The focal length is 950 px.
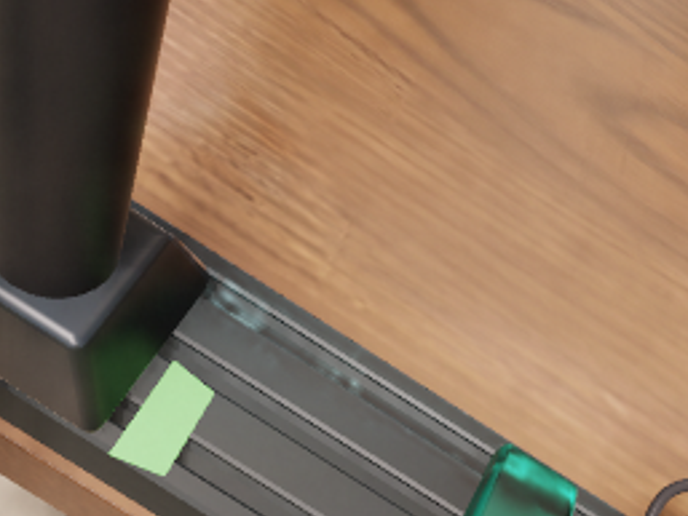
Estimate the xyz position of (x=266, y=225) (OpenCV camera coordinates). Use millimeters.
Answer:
(-22, -9, 280)

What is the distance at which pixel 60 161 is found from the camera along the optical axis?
6.11 inches

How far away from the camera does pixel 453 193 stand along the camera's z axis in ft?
1.016

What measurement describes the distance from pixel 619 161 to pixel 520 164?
4.3cm

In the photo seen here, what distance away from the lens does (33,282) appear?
0.184m

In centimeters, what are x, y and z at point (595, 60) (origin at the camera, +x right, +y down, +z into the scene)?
(9.9, -7.7, 37.1)

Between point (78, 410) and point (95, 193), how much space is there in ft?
0.192

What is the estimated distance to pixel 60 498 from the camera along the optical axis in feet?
0.777

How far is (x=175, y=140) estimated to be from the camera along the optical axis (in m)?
0.288

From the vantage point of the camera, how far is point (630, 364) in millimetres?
292

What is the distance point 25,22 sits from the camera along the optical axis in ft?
0.440

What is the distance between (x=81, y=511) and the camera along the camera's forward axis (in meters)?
0.236

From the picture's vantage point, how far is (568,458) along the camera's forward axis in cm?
26.6

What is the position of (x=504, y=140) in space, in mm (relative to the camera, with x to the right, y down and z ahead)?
(56, -40, 331)
